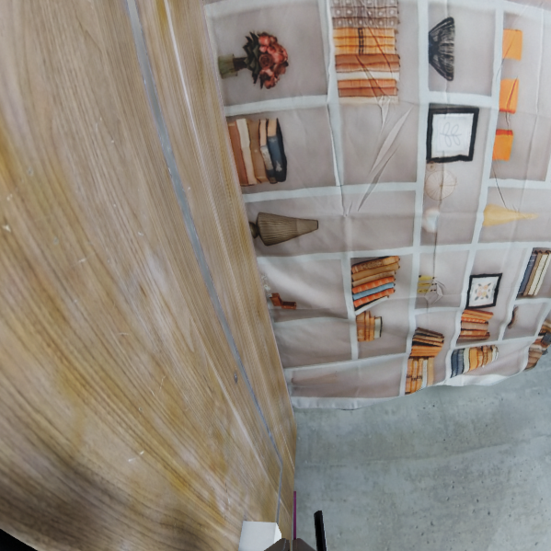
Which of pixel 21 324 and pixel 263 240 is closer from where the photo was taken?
pixel 21 324

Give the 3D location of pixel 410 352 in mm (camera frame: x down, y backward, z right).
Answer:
(220, -941, 391)

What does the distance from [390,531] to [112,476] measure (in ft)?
2.987

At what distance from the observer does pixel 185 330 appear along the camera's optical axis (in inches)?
14.19

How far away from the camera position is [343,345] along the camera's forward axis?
0.912 m

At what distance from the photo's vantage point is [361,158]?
596mm

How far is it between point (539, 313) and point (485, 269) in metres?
0.314

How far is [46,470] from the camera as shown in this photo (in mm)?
143

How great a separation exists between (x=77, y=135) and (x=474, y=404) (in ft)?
4.298

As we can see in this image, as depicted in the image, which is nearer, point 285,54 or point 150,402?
point 150,402

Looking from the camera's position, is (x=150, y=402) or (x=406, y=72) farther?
(x=406, y=72)

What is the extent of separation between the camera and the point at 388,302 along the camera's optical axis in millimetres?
813

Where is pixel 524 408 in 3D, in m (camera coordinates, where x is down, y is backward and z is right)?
(0.466, -0.968, 0.897)

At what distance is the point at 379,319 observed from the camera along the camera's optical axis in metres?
0.833

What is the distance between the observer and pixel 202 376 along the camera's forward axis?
391 millimetres

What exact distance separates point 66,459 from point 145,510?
104 mm

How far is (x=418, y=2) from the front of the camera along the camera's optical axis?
0.412 m

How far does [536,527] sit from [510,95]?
112.9cm

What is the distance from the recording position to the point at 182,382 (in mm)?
337

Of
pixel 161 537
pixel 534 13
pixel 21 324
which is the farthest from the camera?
pixel 534 13

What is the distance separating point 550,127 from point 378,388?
83.6 cm

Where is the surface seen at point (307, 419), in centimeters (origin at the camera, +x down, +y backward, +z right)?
(49.6, -112.9, 10.8)

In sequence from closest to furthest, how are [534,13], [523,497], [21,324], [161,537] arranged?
1. [21,324]
2. [161,537]
3. [534,13]
4. [523,497]
